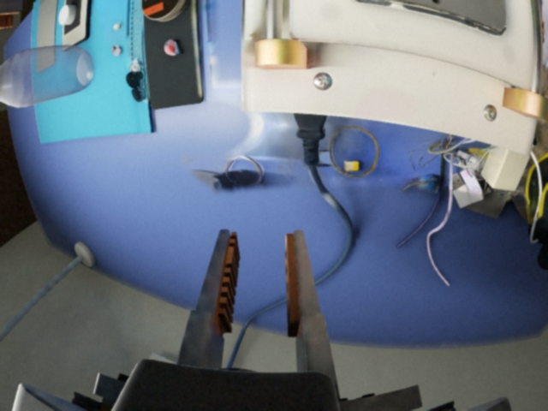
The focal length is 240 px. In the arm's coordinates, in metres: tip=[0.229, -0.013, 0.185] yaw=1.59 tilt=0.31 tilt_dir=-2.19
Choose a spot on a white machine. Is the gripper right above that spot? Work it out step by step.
White machine: at (473, 75)
Spot straight below the gripper: (305, 155)
Gap right in the picture ~ 0.097 m
Gap up in the picture ~ 0.081 m
Picture right, in the arm's axes = (cos(yaw), sin(yaw)) = (cos(1.59), sin(1.59)) = (-0.019, 1.000)
Picture up, in the arm's axes = (-sin(yaw), cos(yaw)) = (-1.000, -0.019)
Move = gap right * picture right + gap up * picture up = 0.097 * (-0.019, 1.000) + 0.081 * (-1.000, -0.019) = (-0.083, 0.095) m
Goal = tip + move = (0.229, -0.013) + (-0.083, 0.095) = (0.146, 0.082) m
Distance to move = sqrt((-0.083)**2 + 0.095**2) = 0.126 m
Lined up (within 0.02 m)? 0.126 >= 0.02, so no
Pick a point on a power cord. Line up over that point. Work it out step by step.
Power cord: at (316, 128)
Spot straight below the gripper: (305, 155)
Gap right in the picture ~ 0.013 m
Gap up in the picture ~ 0.036 m
Picture right, in the arm's axes = (cos(yaw), sin(yaw)) = (cos(1.59), sin(1.59)) = (-0.019, 1.000)
Picture up, in the arm's axes = (-sin(yaw), cos(yaw)) = (-1.000, -0.019)
Move = gap right * picture right + gap up * picture up = 0.013 * (-0.019, 1.000) + 0.036 * (-1.000, -0.019) = (-0.036, 0.012) m
Goal = tip + move = (0.229, -0.013) + (-0.036, 0.012) = (0.193, -0.001) m
Distance to move = sqrt((-0.036)**2 + 0.012**2) = 0.038 m
Already lined up (within 0.02 m)? 0.038 >= 0.02, so no
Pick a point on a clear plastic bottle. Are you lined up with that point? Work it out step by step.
Clear plastic bottle: at (32, 79)
Spot straight below the gripper: (305, 155)
Gap right in the picture ~ -0.261 m
Gap up in the picture ~ 0.113 m
Picture right, in the arm's axes = (cos(yaw), sin(yaw)) = (cos(1.59), sin(1.59)) = (-0.019, 1.000)
Picture up, in the arm's axes = (-sin(yaw), cos(yaw)) = (-1.000, -0.019)
Move = gap right * picture right + gap up * picture up = -0.261 * (-0.019, 1.000) + 0.113 * (-1.000, -0.019) = (-0.108, -0.263) m
Goal = tip + move = (0.229, -0.013) + (-0.108, -0.263) = (0.121, -0.276) m
Distance to move = sqrt((-0.108)**2 + (-0.263)**2) = 0.284 m
Lined up (within 0.02 m)? 0.284 >= 0.02, so no
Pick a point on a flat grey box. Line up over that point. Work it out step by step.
Flat grey box: at (489, 208)
Spot straight below the gripper: (305, 155)
Gap right in the picture ~ 0.200 m
Gap up in the picture ~ -0.026 m
Picture right, in the arm's axes = (cos(yaw), sin(yaw)) = (cos(1.59), sin(1.59)) = (-0.019, 1.000)
Picture up, in the arm's axes = (-sin(yaw), cos(yaw)) = (-1.000, -0.019)
Move = gap right * picture right + gap up * picture up = 0.200 * (-0.019, 1.000) + (-0.026) * (-1.000, -0.019) = (0.022, 0.200) m
Goal = tip + move = (0.229, -0.013) + (0.022, 0.200) = (0.251, 0.187) m
Distance to move = sqrt(0.022**2 + 0.200**2) = 0.201 m
Already lined up (within 0.02 m)? 0.201 >= 0.02, so no
